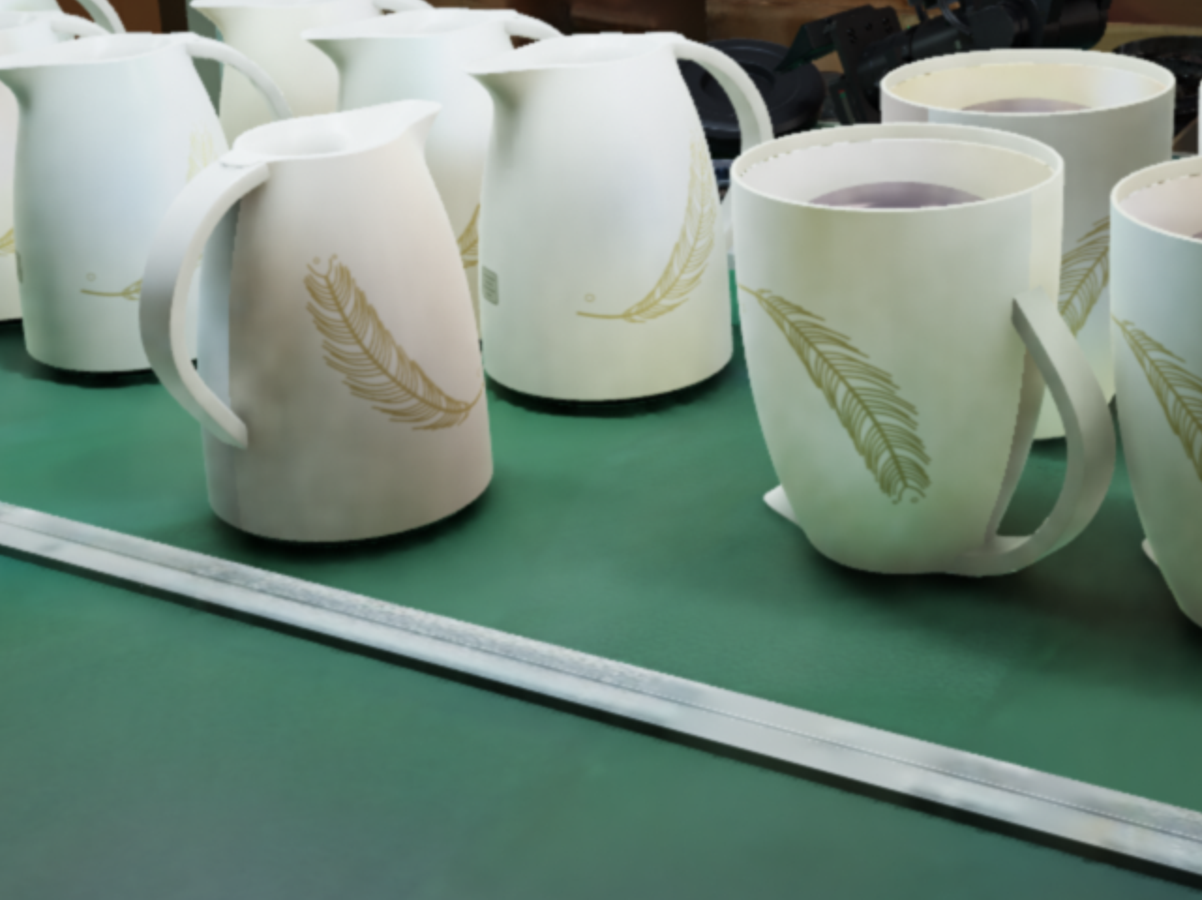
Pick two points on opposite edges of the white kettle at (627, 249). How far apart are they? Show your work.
Real size: about 22.1 cm
Edges: (609, 34), (640, 403)
Apparent size = sqrt((640 - 609)^2 + (403 - 34)^2) = 370 px
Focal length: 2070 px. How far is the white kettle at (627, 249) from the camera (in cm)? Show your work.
Depth = focal length * real size / apparent size = 2070 * 22.1 / 370 = 123.6 cm
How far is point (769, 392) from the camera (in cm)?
95.3
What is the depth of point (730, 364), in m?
1.248
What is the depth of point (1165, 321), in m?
0.837
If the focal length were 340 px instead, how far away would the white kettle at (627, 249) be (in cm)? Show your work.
Depth = focal length * real size / apparent size = 340 * 22.1 / 370 = 20.3 cm
